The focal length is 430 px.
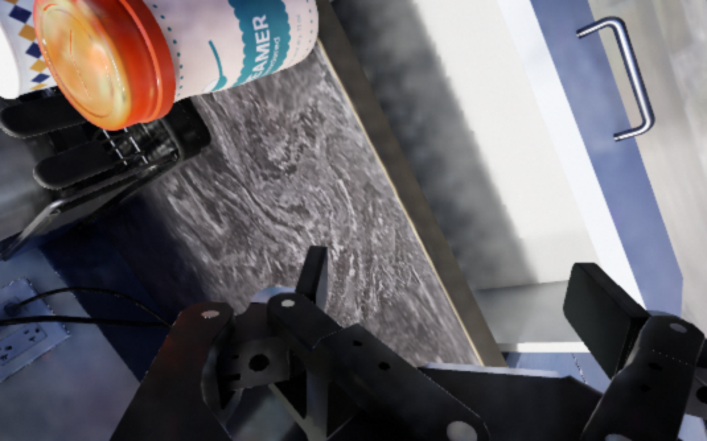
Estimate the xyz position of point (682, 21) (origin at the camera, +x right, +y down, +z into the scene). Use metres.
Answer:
(0.652, -0.394, 0.874)

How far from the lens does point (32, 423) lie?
25.32 inches

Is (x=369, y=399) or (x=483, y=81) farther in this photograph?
(x=483, y=81)

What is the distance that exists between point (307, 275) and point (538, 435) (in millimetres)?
74

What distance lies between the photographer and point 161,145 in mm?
500

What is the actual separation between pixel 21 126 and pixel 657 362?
0.430 metres

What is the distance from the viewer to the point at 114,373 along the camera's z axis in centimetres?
73.6

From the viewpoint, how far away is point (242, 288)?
59.2cm

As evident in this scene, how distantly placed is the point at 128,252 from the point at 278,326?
2.447 ft

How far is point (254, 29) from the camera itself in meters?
0.273

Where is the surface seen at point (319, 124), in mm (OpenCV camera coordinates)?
(-30, -84, 379)

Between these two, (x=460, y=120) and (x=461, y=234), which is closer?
(x=460, y=120)

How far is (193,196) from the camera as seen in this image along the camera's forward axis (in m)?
0.546

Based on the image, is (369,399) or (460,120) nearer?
(369,399)

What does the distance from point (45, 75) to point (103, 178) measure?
15.74 inches

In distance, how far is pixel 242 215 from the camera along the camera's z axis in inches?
20.01

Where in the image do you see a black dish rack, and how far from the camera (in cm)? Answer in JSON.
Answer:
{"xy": [89, 170], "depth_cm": 37.9}

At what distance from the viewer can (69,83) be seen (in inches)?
9.33
